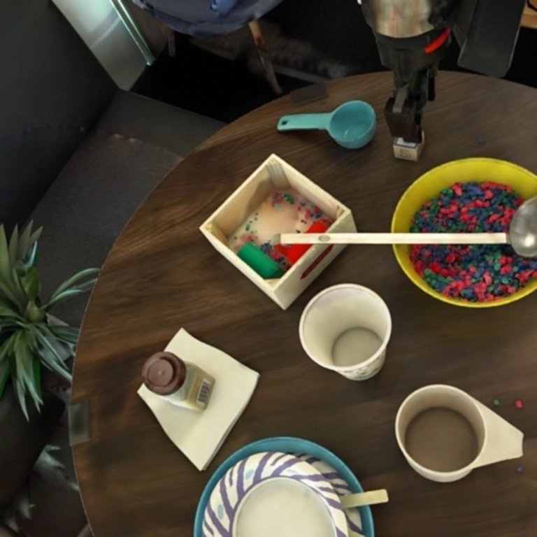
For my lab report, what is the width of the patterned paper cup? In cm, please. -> 8.8
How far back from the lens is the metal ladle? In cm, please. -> 65.0
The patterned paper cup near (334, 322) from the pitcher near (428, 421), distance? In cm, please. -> 14.4
